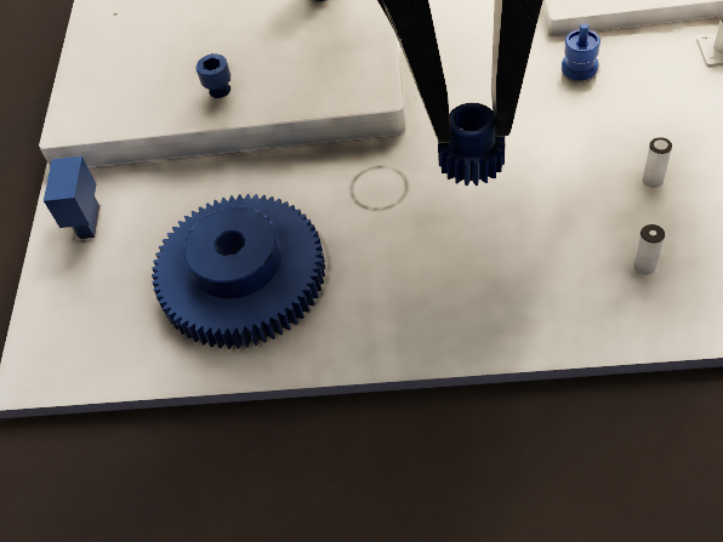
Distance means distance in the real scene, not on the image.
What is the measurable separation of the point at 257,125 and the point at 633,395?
174 millimetres

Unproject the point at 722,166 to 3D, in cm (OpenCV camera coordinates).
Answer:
(13.3, -3.8, 33.9)

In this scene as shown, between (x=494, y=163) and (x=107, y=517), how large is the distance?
6.75 inches

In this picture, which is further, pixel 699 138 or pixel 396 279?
pixel 699 138

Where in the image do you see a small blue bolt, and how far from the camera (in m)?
(217, 75), 0.358 m

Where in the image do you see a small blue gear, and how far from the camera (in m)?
[465,147], 0.297 m

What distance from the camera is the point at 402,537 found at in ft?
0.909

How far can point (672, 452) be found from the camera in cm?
28.4

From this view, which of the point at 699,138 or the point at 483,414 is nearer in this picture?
the point at 483,414

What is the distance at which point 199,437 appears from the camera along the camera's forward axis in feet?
0.997

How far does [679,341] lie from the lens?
0.981ft

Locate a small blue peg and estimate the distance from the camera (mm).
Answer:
(578, 61), 364 mm

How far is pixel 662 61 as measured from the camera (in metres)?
0.373

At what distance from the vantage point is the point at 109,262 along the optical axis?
0.344 meters

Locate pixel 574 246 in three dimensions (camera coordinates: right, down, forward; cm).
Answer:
(7.5, -0.9, 32.5)

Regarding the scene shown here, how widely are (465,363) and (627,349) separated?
0.053 metres

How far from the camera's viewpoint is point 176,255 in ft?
1.081

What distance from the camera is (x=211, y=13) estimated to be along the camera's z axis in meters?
0.403

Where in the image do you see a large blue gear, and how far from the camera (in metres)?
[201, 266], 0.312 metres

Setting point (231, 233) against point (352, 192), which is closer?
point (231, 233)

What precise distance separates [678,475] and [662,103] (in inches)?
6.01
